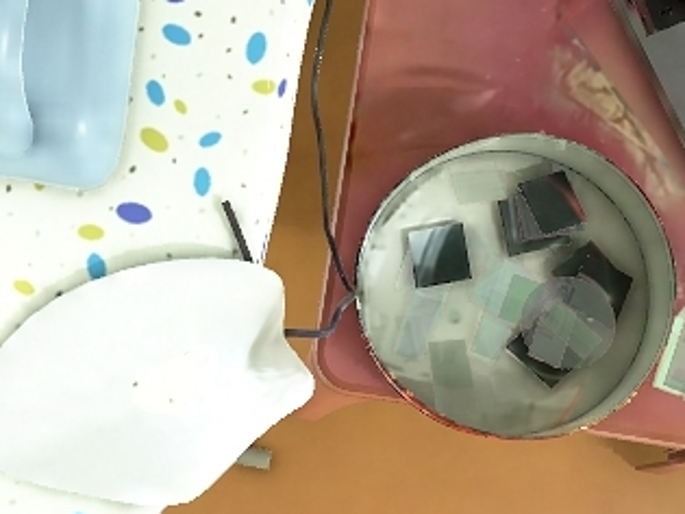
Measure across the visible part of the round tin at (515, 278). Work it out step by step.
True size ≈ 27.2 cm
Endpoints: (515, 132), (515, 439)
Size in pixels = 439 − 132 = 307 px
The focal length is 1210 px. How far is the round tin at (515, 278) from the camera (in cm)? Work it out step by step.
Distance = focal length × true size ÷ size in pixels = 1210 × 27.2 ÷ 307 = 107.2 cm
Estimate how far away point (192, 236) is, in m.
0.82
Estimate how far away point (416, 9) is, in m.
1.16
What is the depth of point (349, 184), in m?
1.14
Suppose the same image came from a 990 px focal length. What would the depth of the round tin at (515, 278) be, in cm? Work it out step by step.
Distance = focal length × true size ÷ size in pixels = 990 × 27.2 ÷ 307 = 87.7 cm
